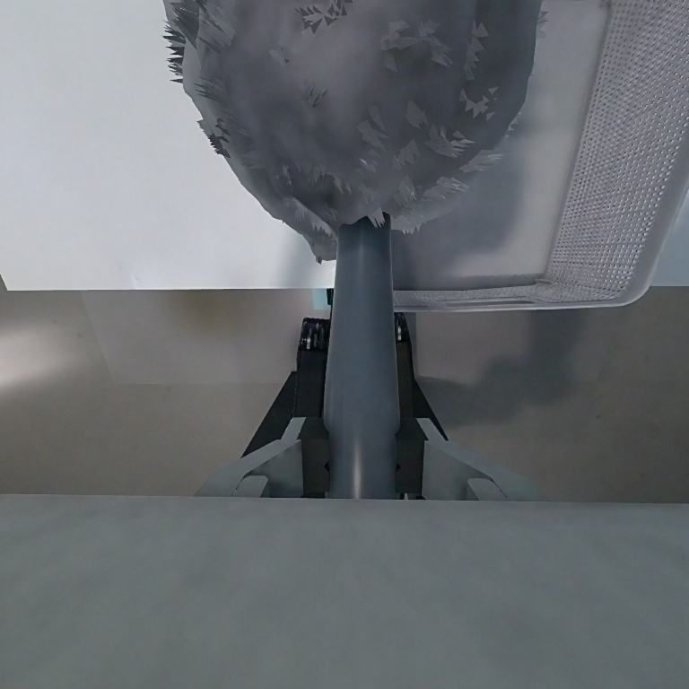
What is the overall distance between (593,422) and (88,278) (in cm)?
207.3

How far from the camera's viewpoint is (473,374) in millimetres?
1225

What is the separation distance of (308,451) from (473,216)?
15.15 inches

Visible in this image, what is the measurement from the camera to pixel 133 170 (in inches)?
13.01

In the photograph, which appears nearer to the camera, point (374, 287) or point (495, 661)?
point (495, 661)

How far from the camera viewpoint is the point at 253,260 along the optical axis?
36.3cm

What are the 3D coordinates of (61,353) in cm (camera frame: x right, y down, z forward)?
(-153.6, 5.1, 127.3)

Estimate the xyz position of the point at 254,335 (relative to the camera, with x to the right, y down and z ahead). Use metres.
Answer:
(-0.461, -0.048, 1.200)

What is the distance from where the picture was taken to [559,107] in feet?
0.95

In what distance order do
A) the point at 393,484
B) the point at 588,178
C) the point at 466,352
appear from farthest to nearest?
the point at 466,352, the point at 588,178, the point at 393,484

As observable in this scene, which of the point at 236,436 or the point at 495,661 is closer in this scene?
the point at 495,661

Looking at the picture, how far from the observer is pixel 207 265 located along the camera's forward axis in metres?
0.37

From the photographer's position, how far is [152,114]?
0.31 metres

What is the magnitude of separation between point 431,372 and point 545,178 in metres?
1.01

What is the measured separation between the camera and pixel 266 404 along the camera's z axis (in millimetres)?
1327

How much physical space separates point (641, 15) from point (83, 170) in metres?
0.68

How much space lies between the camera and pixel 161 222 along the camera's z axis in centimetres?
35.0
